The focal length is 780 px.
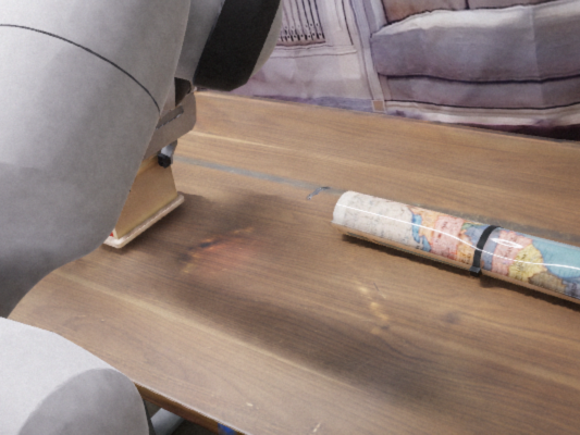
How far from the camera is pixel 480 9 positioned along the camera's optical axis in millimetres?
1200

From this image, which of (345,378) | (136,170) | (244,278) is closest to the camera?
(136,170)

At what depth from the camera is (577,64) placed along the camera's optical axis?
3.894ft

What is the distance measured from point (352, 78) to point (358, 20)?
11.9 centimetres

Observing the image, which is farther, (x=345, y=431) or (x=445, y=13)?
(x=445, y=13)

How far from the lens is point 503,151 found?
1.26 meters

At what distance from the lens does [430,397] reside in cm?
82.1

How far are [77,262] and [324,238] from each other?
372 mm

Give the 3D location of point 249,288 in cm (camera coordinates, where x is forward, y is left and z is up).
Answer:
(103.6, 5.4, -9.5)

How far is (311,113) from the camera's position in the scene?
1.50 meters

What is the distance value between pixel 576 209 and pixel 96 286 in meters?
0.68

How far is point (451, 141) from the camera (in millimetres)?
1313

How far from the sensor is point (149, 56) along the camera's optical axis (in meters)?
0.43

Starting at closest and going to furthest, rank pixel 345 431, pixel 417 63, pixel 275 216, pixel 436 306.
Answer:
1. pixel 345 431
2. pixel 436 306
3. pixel 275 216
4. pixel 417 63

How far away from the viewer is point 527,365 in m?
0.84

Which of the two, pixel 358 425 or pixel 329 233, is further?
pixel 329 233

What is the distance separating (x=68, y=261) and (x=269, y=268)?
2.094 ft

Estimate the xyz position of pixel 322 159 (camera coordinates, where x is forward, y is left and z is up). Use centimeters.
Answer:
(132.8, -5.6, 10.0)

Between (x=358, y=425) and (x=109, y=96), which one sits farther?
(x=358, y=425)

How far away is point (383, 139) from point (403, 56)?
149 mm

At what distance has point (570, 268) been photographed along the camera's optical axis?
88.9 centimetres

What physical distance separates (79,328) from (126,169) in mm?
644

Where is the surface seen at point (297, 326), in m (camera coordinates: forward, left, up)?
(0.953, -0.009, -0.134)
